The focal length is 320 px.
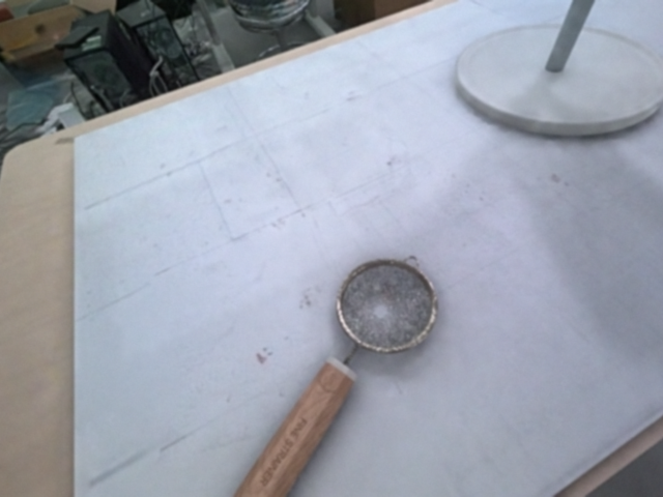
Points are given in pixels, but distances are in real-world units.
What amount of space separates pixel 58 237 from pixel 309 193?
0.879 feet

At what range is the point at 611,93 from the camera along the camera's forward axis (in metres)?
0.305

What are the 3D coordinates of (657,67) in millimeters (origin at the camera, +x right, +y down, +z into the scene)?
(337, -187, 316)

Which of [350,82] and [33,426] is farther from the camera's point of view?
[350,82]

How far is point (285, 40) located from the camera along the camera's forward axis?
1298 mm

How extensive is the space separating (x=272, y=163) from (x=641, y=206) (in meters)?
0.325

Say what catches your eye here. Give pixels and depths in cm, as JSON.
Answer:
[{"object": "white stand", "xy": [607, 77], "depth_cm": 32.0}, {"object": "small mesh strainer", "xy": [329, 381], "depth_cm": 18.6}]

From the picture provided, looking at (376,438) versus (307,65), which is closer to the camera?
(376,438)

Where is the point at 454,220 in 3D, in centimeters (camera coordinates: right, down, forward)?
(10.3, -2.4, 26.1)

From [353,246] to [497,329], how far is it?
12.0 centimetres

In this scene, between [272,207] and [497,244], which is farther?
[272,207]

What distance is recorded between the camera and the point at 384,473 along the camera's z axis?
0.175 meters

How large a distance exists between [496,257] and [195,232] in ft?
0.840

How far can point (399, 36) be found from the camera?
444 millimetres

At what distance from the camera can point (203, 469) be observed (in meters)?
0.188

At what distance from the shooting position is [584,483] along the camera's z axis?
0.176 m

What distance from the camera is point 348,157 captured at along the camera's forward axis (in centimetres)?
31.9

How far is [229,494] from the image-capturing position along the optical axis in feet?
0.588
